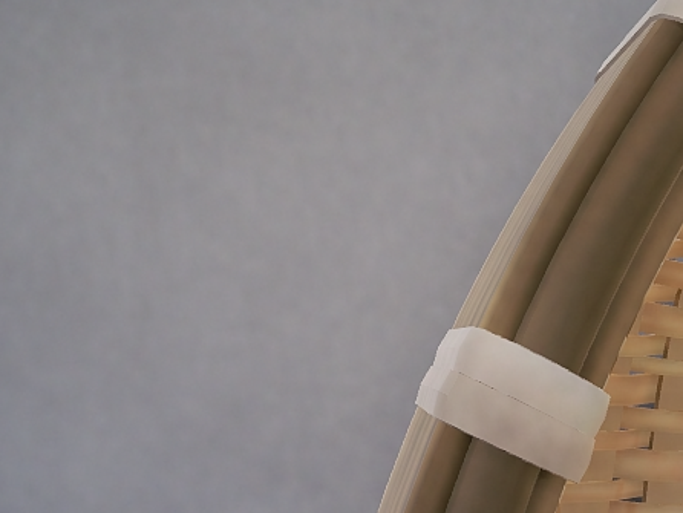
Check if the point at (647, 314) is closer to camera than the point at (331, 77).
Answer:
Yes
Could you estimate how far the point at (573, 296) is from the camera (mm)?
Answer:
61 mm
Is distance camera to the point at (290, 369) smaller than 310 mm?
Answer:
Yes
